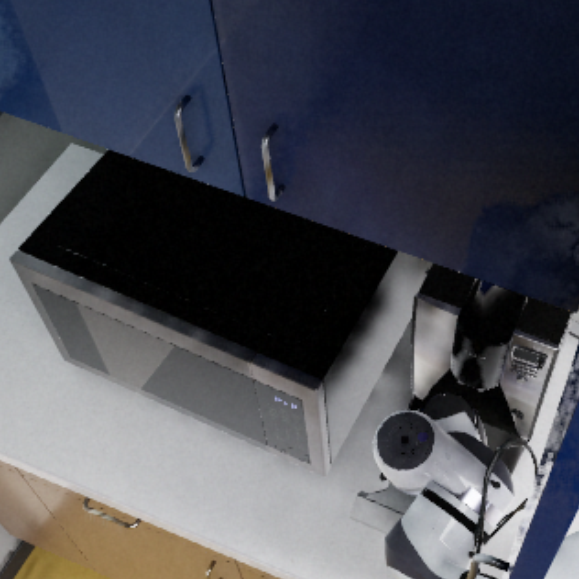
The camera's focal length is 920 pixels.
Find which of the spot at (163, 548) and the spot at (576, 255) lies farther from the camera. the spot at (163, 548)
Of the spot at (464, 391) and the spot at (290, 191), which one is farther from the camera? the spot at (464, 391)
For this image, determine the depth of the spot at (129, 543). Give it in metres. approximately 1.92 m
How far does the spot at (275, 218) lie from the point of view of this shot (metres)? approximately 1.45 m
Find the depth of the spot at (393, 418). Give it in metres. approximately 1.09 m
